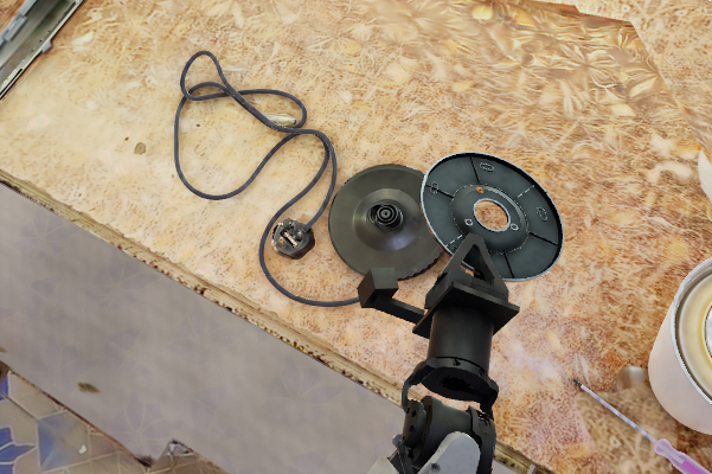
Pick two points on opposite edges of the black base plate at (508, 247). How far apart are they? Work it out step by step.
True size ≈ 16.5 cm
Edge pixels: (421, 182), (562, 247)
Apparent size = √((562 − 421)² + (247 − 182)²) = 155 px
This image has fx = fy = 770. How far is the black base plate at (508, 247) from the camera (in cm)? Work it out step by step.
Distance = focal length × true size / apparent size = 770 × 16.5 / 155 = 82.0 cm
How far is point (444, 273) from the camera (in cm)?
74.6
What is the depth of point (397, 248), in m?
0.959
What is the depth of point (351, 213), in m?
0.993
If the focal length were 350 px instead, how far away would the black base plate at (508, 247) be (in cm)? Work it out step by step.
Distance = focal length × true size / apparent size = 350 × 16.5 / 155 = 37.3 cm
